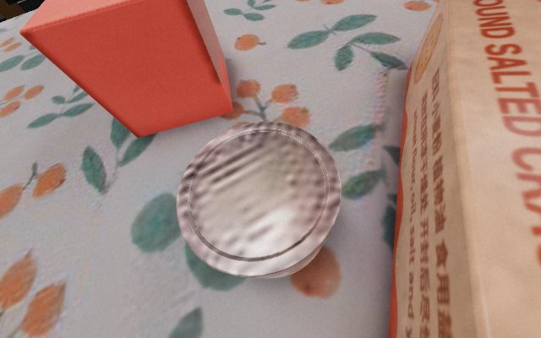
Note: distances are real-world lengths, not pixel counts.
* **dist point 74,308 to point 199,296:** 6.0 cm
* **point 73,266 distance from viewpoint:** 10.3 cm
* **3D distance between point 374,299 and point 173,114:** 14.5 cm
* **depth at point 74,308:** 9.3 cm
* **point 252,218 depth from viewpoint:** 6.3 cm
* **distance camera to point 42,11:** 9.1 cm
